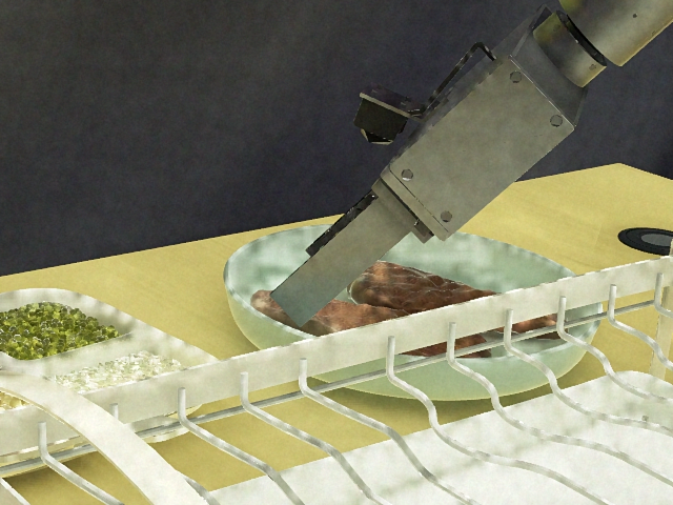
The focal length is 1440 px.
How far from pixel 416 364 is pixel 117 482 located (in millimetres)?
139

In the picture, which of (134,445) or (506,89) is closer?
(134,445)

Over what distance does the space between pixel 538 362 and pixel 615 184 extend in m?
0.539

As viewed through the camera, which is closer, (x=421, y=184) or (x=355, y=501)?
(x=355, y=501)

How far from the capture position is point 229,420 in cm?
68.9

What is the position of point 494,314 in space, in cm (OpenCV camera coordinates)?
(7.1, 2.8, 64.7)

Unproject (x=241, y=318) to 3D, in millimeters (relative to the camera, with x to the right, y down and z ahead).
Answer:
(-49, 34, 749)

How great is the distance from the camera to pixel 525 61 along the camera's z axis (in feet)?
2.159

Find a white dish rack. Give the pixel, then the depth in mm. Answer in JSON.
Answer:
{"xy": [83, 412], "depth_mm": 377}

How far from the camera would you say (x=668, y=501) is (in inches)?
25.08

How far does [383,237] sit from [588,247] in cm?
30.7

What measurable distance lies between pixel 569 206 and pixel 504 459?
1.825ft

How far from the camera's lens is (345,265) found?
28.86 inches

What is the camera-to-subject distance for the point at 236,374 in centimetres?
55.7

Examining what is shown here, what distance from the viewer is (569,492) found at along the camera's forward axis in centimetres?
64.0

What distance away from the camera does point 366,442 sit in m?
0.680

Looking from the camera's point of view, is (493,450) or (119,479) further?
(493,450)

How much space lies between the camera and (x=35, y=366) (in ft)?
2.229
